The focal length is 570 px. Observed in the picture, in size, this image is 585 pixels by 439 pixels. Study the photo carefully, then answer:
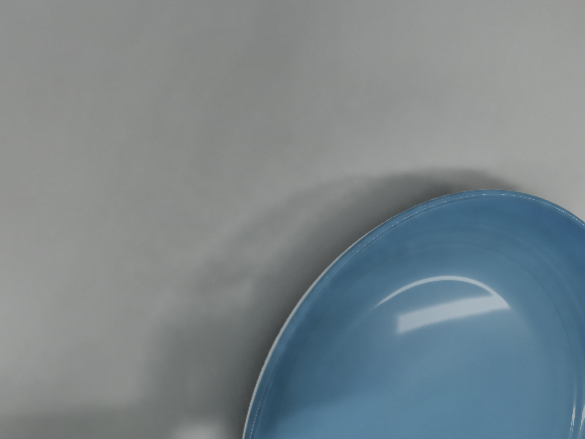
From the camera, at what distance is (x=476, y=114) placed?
24.9 cm

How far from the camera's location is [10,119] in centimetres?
17.0

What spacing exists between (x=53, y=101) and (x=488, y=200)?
15.9 centimetres

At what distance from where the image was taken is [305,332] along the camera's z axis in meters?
0.212

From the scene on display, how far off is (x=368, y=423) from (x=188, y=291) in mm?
92

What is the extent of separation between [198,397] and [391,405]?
80 mm

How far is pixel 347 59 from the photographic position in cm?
22.0

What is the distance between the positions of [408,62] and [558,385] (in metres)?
0.166

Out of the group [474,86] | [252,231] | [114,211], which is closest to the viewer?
[114,211]

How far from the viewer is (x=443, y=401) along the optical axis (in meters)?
0.244

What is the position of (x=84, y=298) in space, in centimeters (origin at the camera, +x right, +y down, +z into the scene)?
(-6.8, 2.6, 18.3)

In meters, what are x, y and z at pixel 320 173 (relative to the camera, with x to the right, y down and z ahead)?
(0.010, -0.017, 0.218)

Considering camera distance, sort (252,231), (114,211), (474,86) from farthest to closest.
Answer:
(474,86) → (252,231) → (114,211)

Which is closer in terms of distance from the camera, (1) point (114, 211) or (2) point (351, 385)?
(1) point (114, 211)

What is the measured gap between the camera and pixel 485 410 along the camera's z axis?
0.255 meters

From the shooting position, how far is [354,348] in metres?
0.225

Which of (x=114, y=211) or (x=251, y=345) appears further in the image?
(x=251, y=345)

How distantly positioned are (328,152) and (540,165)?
109mm

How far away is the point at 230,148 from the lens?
0.202 metres

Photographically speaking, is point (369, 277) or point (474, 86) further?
point (474, 86)

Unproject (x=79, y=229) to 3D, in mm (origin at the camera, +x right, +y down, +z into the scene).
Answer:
(-69, 3, 181)

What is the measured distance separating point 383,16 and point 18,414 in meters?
0.193

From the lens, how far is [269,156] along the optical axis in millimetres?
208
